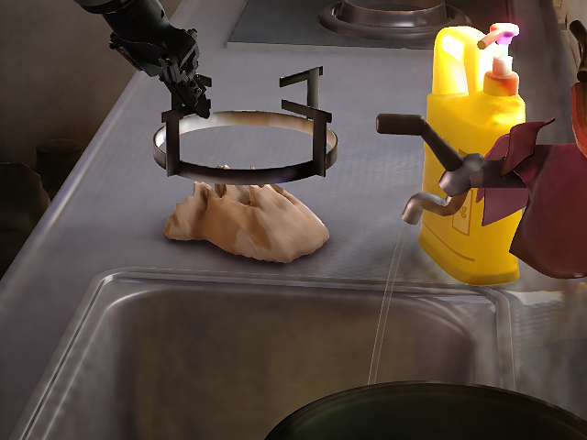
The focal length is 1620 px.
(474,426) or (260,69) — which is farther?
(260,69)

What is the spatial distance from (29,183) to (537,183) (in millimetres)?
2237

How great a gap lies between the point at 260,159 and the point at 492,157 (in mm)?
609

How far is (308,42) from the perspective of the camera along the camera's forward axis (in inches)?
92.96

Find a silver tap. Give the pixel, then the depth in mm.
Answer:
(470, 169), 1310 mm

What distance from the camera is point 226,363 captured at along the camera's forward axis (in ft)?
5.248

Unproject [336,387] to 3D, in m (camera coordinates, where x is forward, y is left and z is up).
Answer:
(1.597, -0.042, -0.165)

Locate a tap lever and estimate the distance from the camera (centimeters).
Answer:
[394, 123], 130.5 centimeters

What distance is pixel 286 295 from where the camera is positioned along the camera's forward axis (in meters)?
1.573

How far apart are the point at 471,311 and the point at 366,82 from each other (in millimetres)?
733

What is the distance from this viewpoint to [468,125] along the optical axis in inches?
60.43

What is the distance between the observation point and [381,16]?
2.402 m

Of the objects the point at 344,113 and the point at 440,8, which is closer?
the point at 344,113

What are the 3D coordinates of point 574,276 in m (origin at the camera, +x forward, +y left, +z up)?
(1.225, -0.212, -0.043)

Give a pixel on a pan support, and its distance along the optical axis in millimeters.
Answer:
[283,173], 1544 millimeters

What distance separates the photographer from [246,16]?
2.497 metres

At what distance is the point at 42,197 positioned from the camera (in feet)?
11.152

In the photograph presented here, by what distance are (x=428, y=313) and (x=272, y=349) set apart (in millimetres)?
161

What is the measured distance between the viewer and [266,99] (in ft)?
7.004

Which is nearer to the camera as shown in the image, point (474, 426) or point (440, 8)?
point (474, 426)
